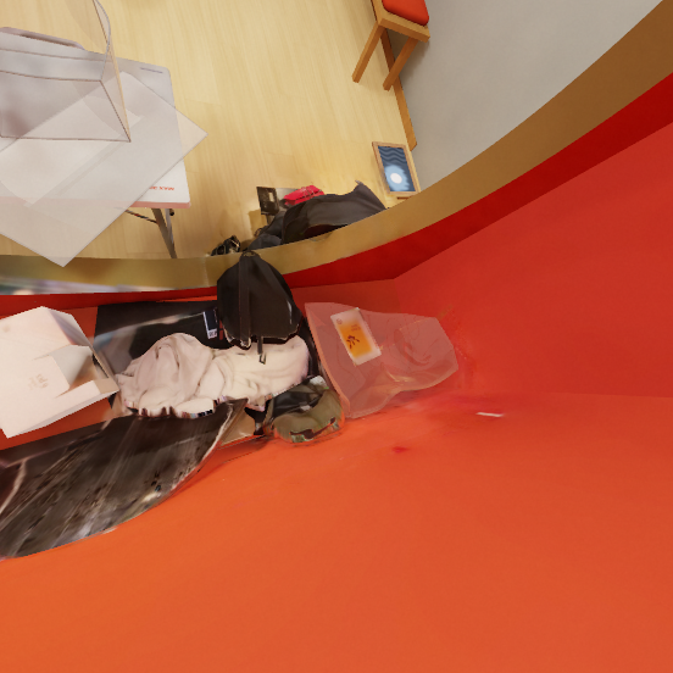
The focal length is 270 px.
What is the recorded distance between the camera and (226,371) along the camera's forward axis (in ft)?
3.387

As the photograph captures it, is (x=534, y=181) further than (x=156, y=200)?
No

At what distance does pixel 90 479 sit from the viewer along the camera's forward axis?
748mm

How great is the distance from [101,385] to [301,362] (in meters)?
0.637

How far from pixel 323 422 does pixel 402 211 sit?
73.9cm

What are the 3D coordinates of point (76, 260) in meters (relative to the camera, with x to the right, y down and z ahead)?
(-0.784, -0.240, 0.829)

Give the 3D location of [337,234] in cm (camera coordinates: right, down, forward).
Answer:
(1.0, -38.7, 98.8)

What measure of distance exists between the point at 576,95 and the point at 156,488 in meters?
1.296

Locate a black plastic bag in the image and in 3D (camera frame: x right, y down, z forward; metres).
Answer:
[12,519], at (-0.725, 0.406, 0.660)

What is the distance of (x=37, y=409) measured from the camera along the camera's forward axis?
0.782 metres

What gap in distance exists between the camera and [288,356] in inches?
43.29

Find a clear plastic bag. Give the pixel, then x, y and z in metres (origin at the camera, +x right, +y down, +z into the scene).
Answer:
(411,357), at (0.342, 0.082, 1.215)

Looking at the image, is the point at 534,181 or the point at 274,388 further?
the point at 274,388

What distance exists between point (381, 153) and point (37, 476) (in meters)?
2.311

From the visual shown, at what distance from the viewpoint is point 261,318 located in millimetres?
1013

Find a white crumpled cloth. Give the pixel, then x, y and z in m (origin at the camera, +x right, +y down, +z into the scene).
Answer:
[190,378], at (-0.493, 0.134, 0.959)

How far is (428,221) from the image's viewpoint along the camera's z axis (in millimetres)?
837

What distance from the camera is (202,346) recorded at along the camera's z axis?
104.6cm

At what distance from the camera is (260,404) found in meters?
1.060

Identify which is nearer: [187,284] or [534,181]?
[534,181]
